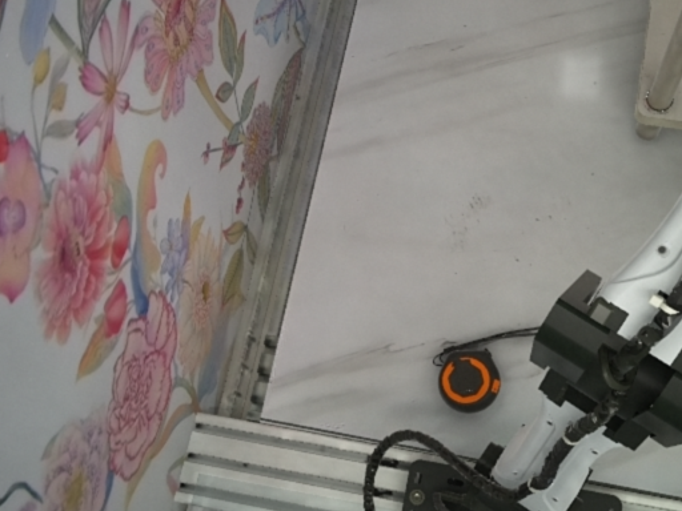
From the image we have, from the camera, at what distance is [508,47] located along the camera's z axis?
100.7cm

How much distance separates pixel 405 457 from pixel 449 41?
1.505 ft

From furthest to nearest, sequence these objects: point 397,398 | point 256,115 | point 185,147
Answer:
1. point 256,115
2. point 397,398
3. point 185,147

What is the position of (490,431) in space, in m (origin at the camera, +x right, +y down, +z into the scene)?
(0.146, 0.172, 0.878)

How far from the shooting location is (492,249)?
3.070 feet

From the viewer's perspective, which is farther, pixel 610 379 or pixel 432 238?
pixel 432 238

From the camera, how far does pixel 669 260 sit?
16.23 inches

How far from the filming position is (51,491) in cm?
65.6

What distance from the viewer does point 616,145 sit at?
3.127ft

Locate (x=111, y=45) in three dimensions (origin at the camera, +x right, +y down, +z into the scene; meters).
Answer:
(-0.154, -0.141, 0.633)

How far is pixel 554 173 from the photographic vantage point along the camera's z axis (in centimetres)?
95.3

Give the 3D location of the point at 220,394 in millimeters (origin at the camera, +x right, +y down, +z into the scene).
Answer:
(-127, 149, 982)

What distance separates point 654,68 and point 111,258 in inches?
22.19

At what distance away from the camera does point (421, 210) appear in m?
0.960

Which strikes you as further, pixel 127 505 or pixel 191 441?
pixel 191 441

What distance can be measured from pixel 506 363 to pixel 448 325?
0.071m

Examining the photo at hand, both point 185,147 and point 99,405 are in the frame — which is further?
point 185,147

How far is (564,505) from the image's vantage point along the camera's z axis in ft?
2.185

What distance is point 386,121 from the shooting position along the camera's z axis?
99.8 centimetres

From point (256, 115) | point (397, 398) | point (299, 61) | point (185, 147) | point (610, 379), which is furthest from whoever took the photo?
point (299, 61)

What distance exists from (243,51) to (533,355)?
0.514m

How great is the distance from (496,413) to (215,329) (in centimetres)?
29.6

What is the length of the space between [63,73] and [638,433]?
1.330 feet
